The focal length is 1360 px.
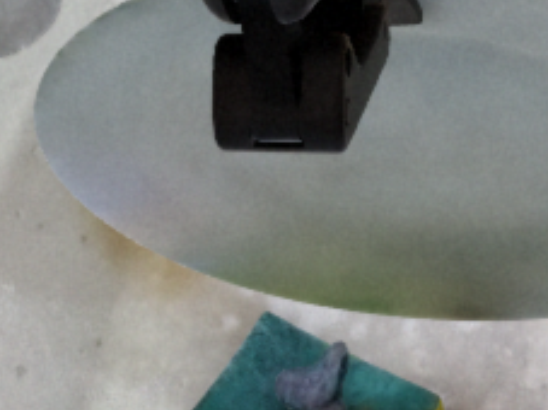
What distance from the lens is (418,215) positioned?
50.0 cm

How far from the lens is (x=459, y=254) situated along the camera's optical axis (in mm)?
517

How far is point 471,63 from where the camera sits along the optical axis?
40.1 centimetres

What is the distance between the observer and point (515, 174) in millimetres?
461

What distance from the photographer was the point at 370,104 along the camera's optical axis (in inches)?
16.94

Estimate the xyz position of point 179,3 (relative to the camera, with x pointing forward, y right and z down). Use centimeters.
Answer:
(36.7, -2.6, -5.5)

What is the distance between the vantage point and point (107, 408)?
2.387ft

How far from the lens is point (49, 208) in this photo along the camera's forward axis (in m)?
0.736

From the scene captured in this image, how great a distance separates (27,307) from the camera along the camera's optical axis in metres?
0.707

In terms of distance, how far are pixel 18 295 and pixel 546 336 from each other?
270mm

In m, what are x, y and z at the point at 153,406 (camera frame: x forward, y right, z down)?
(0.730, -0.064, 0.107)

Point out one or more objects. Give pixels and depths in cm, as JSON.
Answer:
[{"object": "transparent grey container", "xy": [3, 8], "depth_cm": 73.9}]
